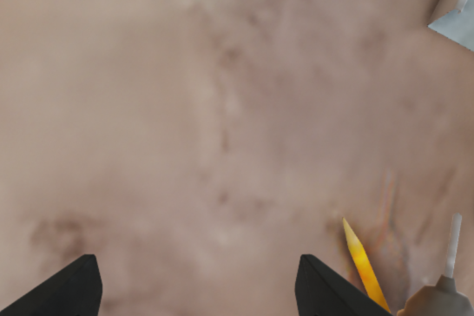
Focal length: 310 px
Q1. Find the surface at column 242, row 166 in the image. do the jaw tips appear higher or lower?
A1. lower

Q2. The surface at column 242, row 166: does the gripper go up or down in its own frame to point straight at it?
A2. down

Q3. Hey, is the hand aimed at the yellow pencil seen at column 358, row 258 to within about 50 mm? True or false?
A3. false

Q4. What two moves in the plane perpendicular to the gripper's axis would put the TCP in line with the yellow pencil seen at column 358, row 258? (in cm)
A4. 8.6 cm to the right; 5.7 cm down

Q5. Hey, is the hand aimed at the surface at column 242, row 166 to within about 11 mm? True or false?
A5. false

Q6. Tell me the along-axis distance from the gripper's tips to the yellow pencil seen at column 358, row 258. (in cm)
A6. 6.4 cm

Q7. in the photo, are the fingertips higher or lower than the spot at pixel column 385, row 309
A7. higher

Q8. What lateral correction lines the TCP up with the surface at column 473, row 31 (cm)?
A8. 15.5 cm to the right

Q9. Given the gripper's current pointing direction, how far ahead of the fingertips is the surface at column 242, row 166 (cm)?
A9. 9.2 cm

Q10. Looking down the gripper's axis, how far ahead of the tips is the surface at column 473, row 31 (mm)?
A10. 131 mm

